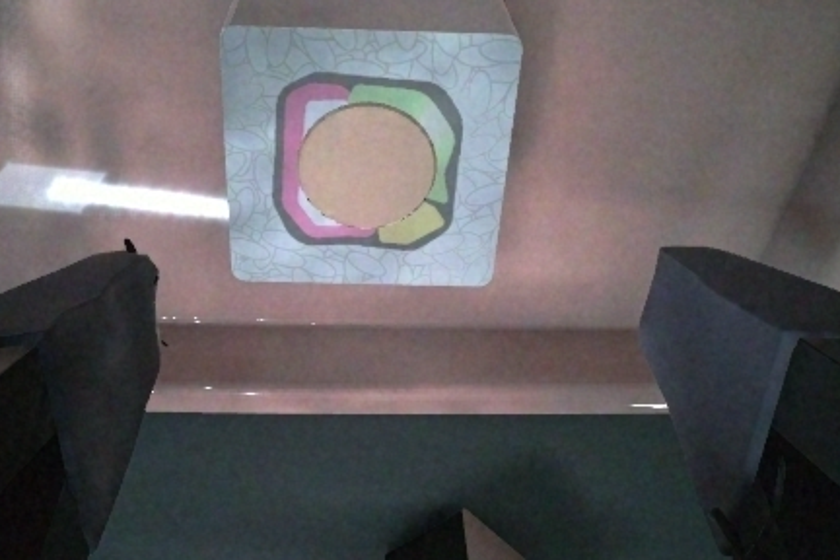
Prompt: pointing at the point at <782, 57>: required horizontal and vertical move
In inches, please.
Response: right by 2 in, up by 0 in

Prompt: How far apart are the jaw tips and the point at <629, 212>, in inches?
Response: roughly 3 in

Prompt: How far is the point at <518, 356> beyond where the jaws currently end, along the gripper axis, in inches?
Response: roughly 2 in

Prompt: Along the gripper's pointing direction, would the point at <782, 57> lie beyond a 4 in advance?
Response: no

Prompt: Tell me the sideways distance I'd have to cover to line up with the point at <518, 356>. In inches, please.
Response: right by 1 in

